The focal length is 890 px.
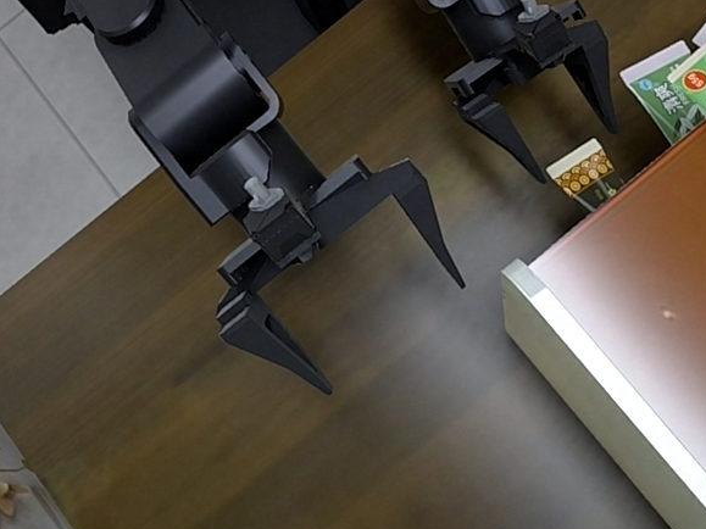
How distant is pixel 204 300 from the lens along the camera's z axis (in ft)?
2.866

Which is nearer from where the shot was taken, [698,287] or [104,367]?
[698,287]

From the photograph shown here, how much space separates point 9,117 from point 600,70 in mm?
1435

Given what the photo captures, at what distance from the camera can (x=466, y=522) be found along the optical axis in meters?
0.799

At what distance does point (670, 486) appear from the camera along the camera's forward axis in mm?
482

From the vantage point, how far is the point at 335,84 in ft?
2.895

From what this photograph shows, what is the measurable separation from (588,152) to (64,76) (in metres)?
1.364

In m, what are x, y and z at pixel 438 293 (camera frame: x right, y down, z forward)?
(0.080, 0.027, 0.834)

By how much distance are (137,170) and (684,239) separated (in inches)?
53.89

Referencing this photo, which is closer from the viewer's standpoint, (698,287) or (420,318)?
(698,287)

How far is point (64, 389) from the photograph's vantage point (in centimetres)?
88.5

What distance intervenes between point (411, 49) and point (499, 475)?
0.415 m

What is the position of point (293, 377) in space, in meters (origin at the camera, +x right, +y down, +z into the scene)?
(-0.055, 0.105, 0.847)

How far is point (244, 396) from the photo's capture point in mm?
852

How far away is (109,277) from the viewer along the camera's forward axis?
2.935ft

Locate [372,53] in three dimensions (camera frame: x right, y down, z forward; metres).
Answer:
(0.020, -0.209, 0.881)

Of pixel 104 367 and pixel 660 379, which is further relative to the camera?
pixel 104 367

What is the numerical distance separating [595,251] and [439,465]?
370 mm

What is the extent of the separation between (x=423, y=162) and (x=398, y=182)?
0.365m

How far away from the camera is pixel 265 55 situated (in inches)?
56.88

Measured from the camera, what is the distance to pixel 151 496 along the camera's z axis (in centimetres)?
85.4
